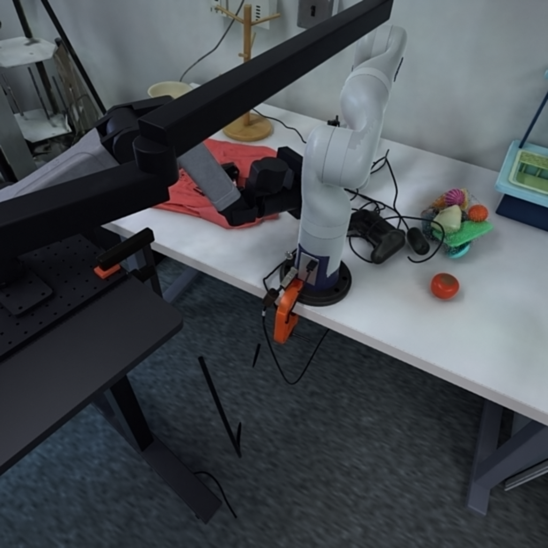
[request] Which is at a greater distance from the camera, the spot at 485,451 or the black game controller @ 393,244?
[reply] the spot at 485,451
[request] Estimate, in the real 3D scene, the distance from the spot at 429,209 to the red toy tomato @ 441,283.
[reply] about 24.2 cm
[request] Which sits in front relative to the camera, the blue toy sink @ 517,176 or the red toy tomato @ 441,283?
[reply] the red toy tomato
[request] What's the z-distance of the spot at 250,39 from the camera?
[reply] about 114.9 cm
[request] Can you tell how far the spot at 180,86 is from the camera?
[reply] about 146.9 cm
[request] What's the as-the-crow-flies distance from the blue toy sink @ 517,176 to the black game controller @ 393,244?
[reply] about 48.5 cm
